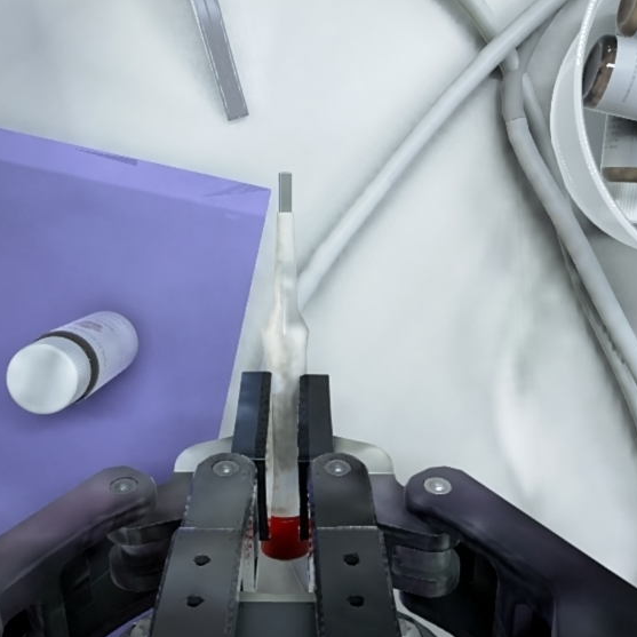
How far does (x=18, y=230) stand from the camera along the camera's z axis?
1.039 feet

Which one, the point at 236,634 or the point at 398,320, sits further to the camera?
the point at 398,320

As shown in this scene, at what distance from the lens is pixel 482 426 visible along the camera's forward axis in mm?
327

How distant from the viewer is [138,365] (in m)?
0.322

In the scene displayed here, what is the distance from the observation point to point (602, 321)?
31.2 cm

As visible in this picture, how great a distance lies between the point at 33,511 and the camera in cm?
32.9

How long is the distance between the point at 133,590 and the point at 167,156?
0.630ft

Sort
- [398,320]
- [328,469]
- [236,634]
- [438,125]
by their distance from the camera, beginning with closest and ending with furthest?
[236,634] → [328,469] → [438,125] → [398,320]

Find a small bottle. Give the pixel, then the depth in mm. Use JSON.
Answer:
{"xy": [62, 355], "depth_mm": 245}

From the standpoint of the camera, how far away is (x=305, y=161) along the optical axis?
0.316m

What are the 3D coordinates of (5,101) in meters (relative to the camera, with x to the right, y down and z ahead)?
(-0.116, -0.080, 0.314)

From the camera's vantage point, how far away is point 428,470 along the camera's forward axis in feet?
0.536

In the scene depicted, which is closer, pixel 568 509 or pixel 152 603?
pixel 152 603

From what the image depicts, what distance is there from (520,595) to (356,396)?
0.609 ft

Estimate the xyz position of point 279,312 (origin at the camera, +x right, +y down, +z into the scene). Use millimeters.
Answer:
(-9, -1, 201)

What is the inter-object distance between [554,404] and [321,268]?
106 millimetres

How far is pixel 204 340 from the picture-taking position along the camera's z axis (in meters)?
0.321

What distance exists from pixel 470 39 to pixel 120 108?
0.131 metres
